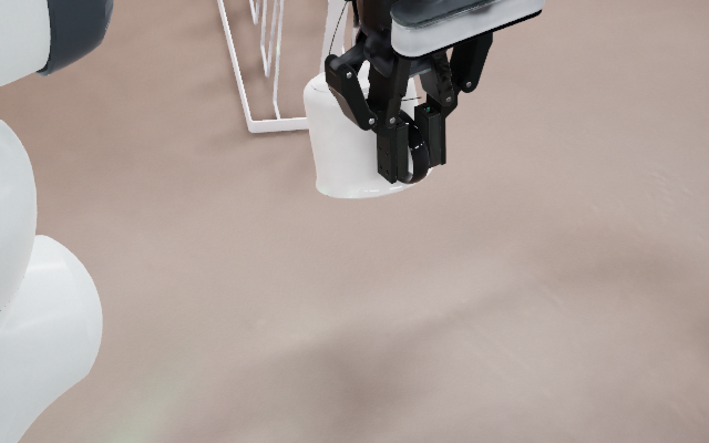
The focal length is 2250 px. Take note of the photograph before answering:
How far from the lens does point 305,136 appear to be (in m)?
2.011

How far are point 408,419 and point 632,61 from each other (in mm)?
494

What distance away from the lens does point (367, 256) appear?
1.921 m

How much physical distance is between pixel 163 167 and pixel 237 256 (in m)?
0.119

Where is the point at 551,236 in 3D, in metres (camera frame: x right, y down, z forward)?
(0.171, 0.013, 1.959)

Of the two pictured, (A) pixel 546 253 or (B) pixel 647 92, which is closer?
(A) pixel 546 253

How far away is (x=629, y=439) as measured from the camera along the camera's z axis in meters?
1.815

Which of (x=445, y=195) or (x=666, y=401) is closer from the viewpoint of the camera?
(x=666, y=401)

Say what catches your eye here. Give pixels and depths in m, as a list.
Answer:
- white wire dish rack (275, 125): 2.006 m

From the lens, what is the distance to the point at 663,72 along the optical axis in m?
2.117

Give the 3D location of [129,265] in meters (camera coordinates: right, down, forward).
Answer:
(-0.189, 0.037, 1.887)

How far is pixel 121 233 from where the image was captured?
1911mm

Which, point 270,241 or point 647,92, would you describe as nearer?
point 270,241

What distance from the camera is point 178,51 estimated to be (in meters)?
2.070

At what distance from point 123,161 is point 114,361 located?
0.225 meters

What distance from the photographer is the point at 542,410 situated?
71.89 inches

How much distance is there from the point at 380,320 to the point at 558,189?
0.231 metres

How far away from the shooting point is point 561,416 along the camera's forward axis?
1823 millimetres
